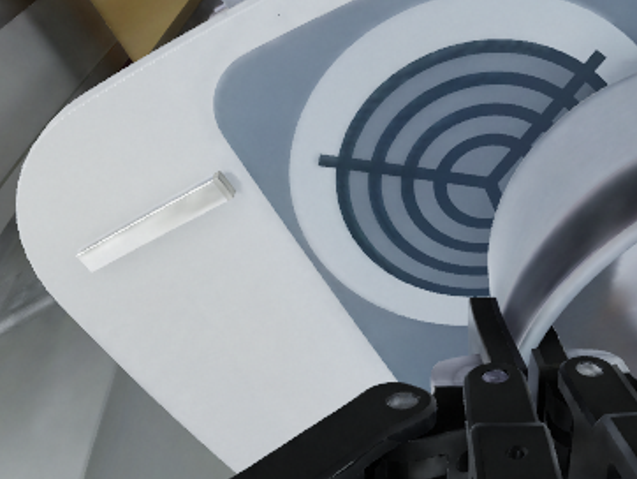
What's the camera-distance offset of the spot at pixel <618, 87> beyond the spot at pixel <250, 476>? (in inches) Round it. Say it as you would aloud.
Two inches
Camera distance of the spot at pixel <630, 157>? (in inches) Round it. Say it as you would aloud.
Five inches
how far away is the small silver bar seen at <157, 219> from the camera in this shot
(in inches) Round it. Say it as you would aloud.
Eight inches
what depth is the spot at pixel <634, 471> at
(in inches) Round it. Say it as you would aloud.
Three inches
